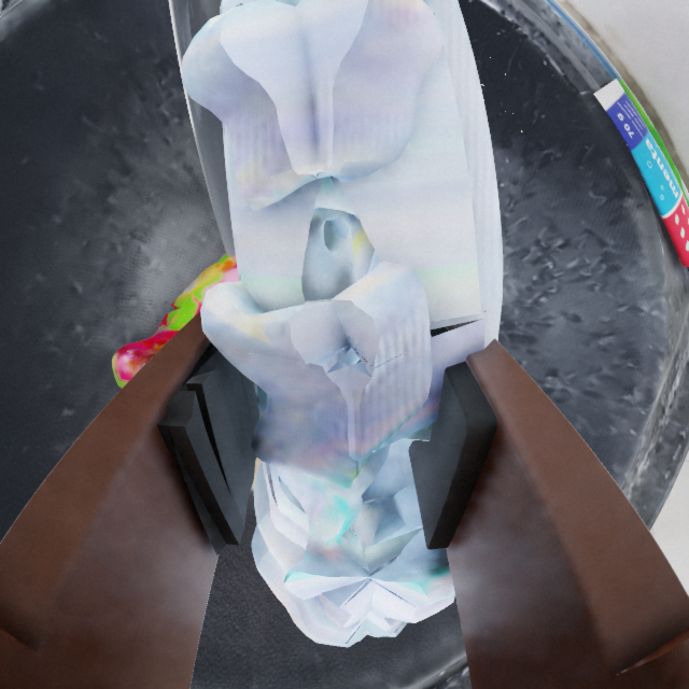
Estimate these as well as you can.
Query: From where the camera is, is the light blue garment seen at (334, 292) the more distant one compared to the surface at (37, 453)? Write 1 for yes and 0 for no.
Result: 0
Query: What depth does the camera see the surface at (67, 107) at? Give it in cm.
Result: 13.0
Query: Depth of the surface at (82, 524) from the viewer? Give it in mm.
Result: 17
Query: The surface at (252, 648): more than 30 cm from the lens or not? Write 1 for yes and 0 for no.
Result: 0
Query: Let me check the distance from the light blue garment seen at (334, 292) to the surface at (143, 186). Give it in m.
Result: 0.264
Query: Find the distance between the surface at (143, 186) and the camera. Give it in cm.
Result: 21.9
